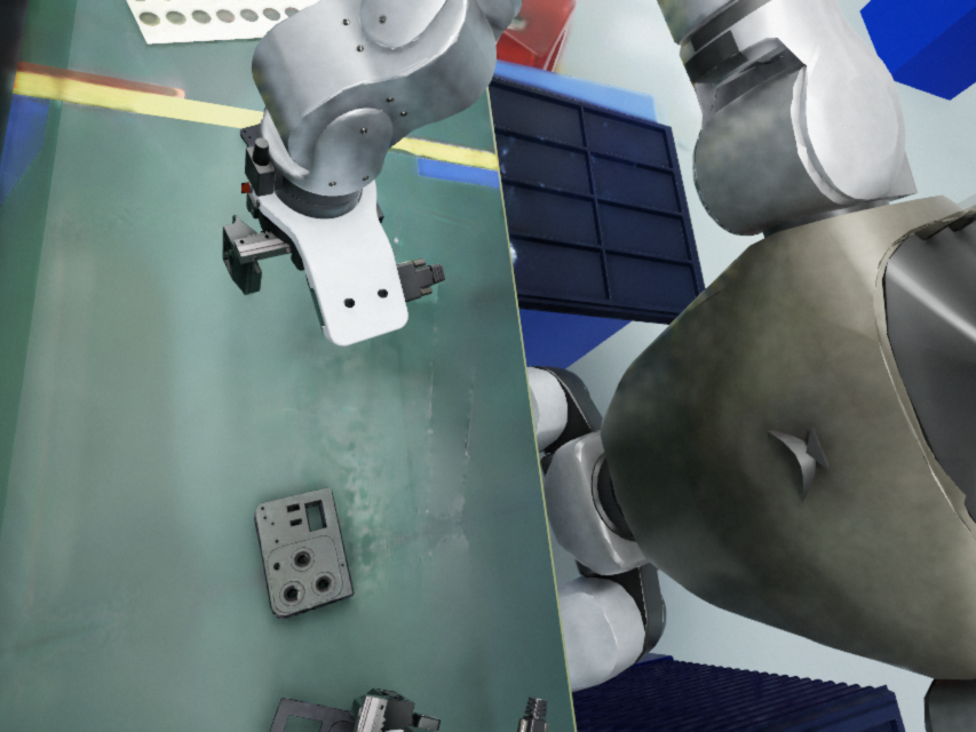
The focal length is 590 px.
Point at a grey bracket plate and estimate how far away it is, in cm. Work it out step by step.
Position in the image: (324, 540)
Endpoints: (290, 496), (313, 606)
Span in the image = sqrt((313 - 290)^2 + (606 - 496)^2) = 112 px
Physical span: about 7.4 cm
Distance = focal length * physical span / span in the image = 590 * 7.4 / 112 = 39.0 cm
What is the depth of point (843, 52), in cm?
25.3
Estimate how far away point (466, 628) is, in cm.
44.7
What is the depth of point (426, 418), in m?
0.491
